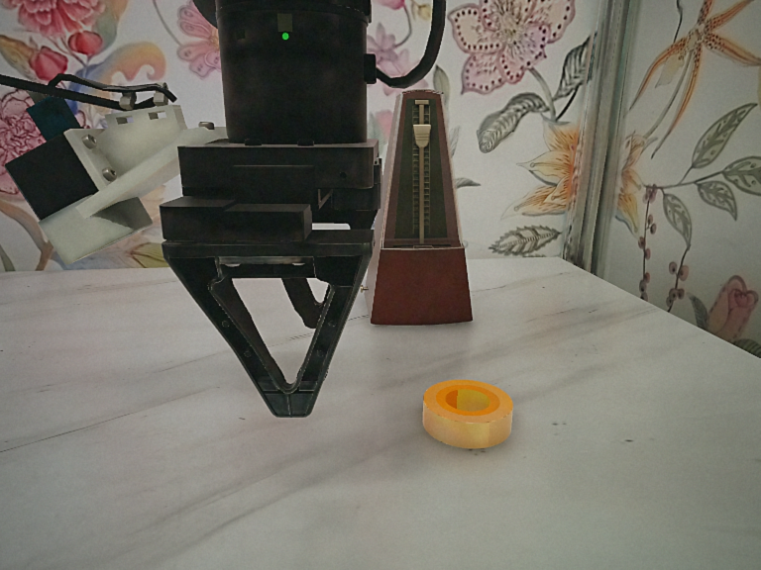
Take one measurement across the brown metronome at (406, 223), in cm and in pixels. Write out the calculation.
True size ~ 19.2 cm
Edges: (393, 110), (419, 325)
Size in the image = sqrt((419 - 393)**2 + (325 - 110)**2) = 217 px
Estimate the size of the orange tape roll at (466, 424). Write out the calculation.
True size ~ 4.9 cm
Edges: (423, 414), (512, 414)
Size in the image = 512 - 423 = 89 px
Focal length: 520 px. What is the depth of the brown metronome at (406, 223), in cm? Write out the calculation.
Distance = focal length * true size / size in the image = 520 * 19.2 / 217 = 46.0 cm
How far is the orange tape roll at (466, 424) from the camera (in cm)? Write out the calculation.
Distance = focal length * true size / size in the image = 520 * 4.9 / 89 = 28.6 cm
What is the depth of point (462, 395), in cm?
31.3
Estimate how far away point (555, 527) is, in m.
0.224
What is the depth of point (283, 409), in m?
0.197
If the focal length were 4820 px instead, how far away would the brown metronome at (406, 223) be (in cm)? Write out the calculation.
Distance = focal length * true size / size in the image = 4820 * 19.2 / 217 = 426.5 cm
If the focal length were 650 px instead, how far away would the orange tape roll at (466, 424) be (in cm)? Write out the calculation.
Distance = focal length * true size / size in the image = 650 * 4.9 / 89 = 35.8 cm
